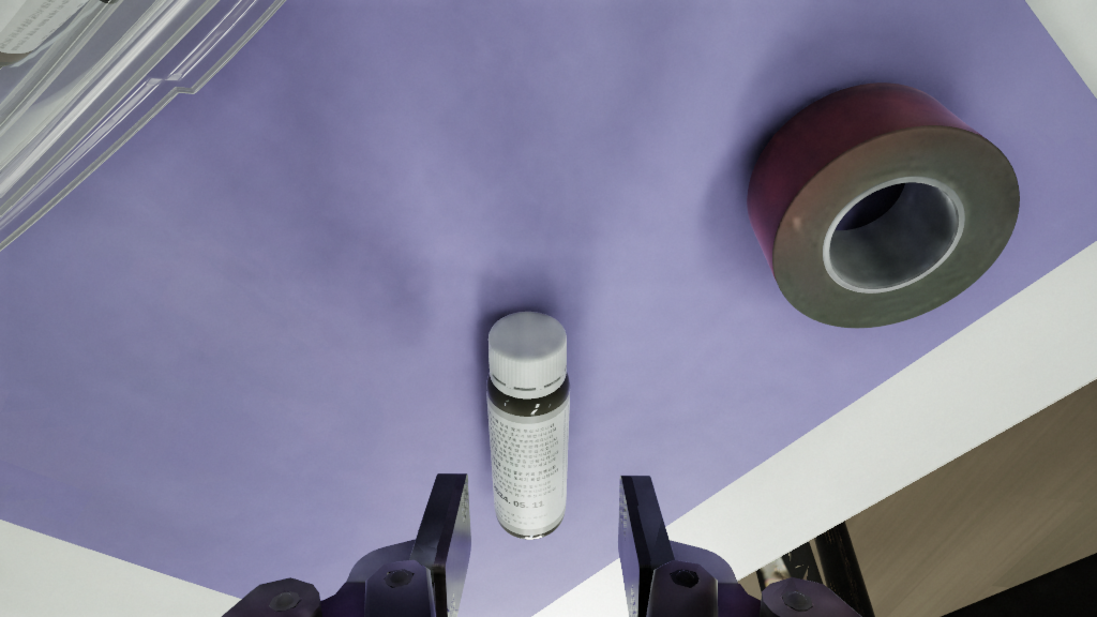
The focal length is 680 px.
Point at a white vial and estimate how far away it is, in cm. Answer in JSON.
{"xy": [540, 373], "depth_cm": 17.6}
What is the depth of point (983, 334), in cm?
20.3
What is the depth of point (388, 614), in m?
0.11
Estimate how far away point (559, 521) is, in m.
0.22
